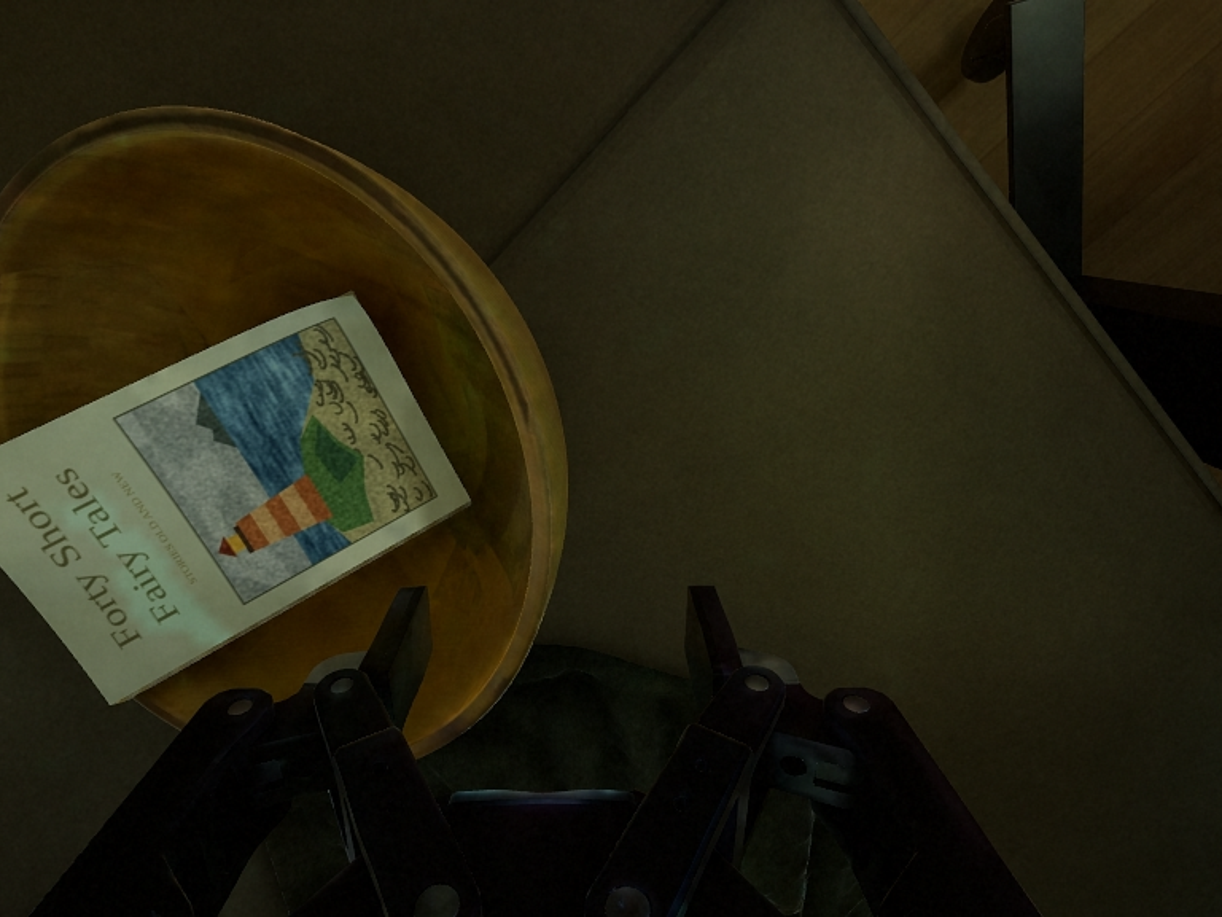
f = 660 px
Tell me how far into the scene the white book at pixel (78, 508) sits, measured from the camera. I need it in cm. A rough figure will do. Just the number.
30
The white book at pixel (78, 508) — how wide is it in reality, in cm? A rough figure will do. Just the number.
13
